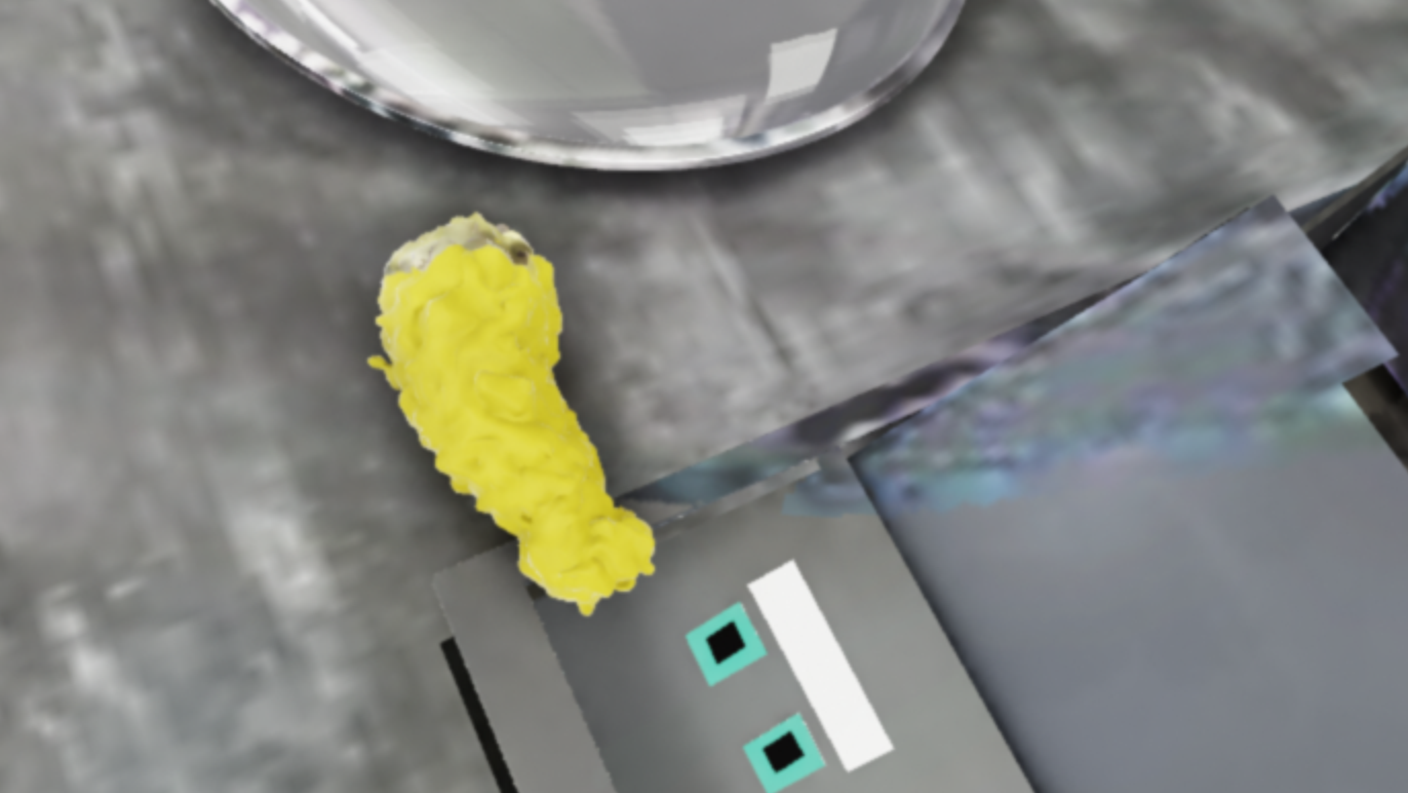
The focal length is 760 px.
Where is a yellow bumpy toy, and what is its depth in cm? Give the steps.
Position in the image: (493, 331)
Opposite edges: (413, 242), (635, 579)
Apparent span = sqrt((635 - 413)**2 + (579 - 242)**2) = 404 px
True span ~ 7.9 cm
Depth = focal length * true span / apparent span = 760 * 7.9 / 404 = 14.9 cm
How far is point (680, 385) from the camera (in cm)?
18.6
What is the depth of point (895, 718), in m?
0.174
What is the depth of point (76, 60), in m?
0.184
